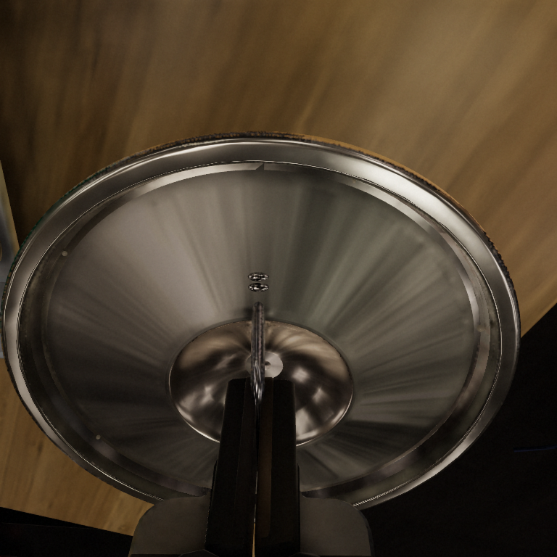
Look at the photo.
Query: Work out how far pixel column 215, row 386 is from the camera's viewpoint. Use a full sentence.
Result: The estimated depth of pixel column 215, row 386 from the camera is 12.1 cm.
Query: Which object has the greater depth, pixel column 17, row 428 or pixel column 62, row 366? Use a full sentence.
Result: Between pixel column 62, row 366 and pixel column 17, row 428, the one that lies farther from the camera is pixel column 17, row 428.
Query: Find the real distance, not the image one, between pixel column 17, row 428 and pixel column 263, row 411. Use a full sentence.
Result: The distance separating pixel column 17, row 428 and pixel column 263, row 411 is roughly 22.7 cm.
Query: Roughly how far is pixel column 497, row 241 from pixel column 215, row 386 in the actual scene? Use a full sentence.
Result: Between pixel column 497, row 241 and pixel column 215, row 386, the distance is 13.4 cm.
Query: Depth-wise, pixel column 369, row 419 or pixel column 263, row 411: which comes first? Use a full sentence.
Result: Comparing pixel column 369, row 419 with pixel column 263, row 411, the nearer to the camera is pixel column 263, row 411.
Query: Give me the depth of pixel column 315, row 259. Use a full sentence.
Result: In this image, the depth of pixel column 315, row 259 is roughly 9.7 cm.
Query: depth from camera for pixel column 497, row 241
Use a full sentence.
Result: In camera coordinates, pixel column 497, row 241 has a depth of 19.2 cm.
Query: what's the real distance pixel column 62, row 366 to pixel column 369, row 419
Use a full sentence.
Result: Pixel column 62, row 366 and pixel column 369, row 419 are 7.8 cm apart.
